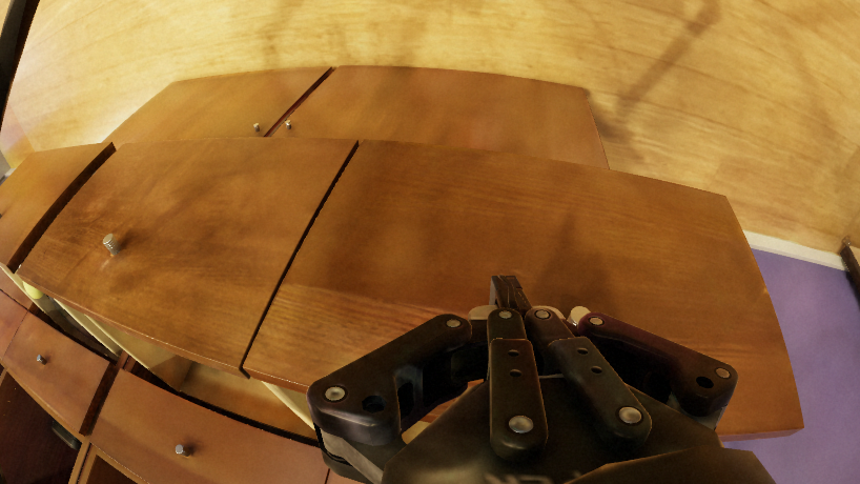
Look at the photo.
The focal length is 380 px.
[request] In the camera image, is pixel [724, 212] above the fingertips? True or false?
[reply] True.
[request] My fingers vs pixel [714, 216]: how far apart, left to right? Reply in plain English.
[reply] From here, 20.9 cm to the right.
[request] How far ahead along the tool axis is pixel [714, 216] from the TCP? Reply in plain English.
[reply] I'd say 10.2 cm.
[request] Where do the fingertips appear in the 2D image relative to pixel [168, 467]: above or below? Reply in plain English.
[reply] In the 2D image, the fingertips are above pixel [168, 467].
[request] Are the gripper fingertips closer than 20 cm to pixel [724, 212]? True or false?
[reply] false
